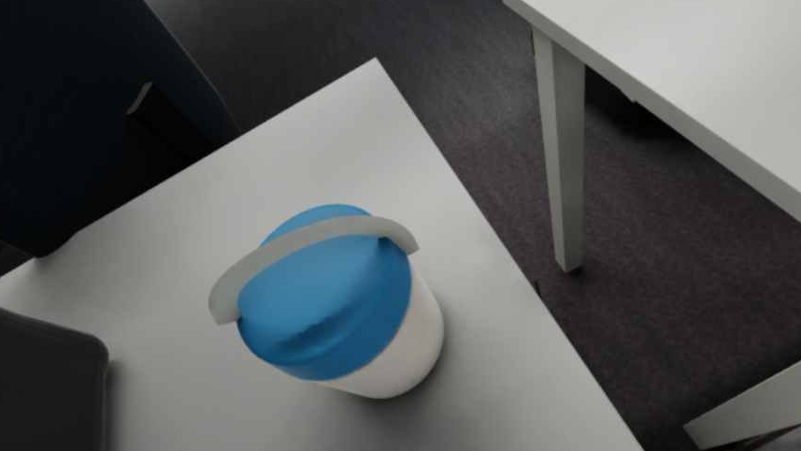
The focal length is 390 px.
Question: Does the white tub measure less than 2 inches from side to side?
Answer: no

